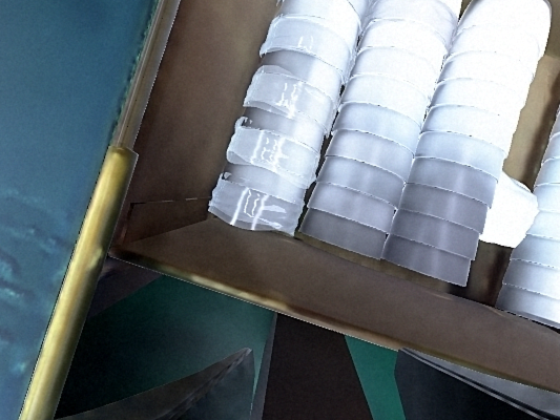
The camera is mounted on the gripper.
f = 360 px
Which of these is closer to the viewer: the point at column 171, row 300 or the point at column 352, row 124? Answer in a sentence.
The point at column 352, row 124 is nearer.

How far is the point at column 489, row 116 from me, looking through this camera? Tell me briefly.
Approximately 42.2 cm.

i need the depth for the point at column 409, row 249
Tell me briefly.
Depth: 44.8 cm.

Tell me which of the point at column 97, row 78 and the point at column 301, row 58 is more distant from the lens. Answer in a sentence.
I'd go with the point at column 301, row 58.

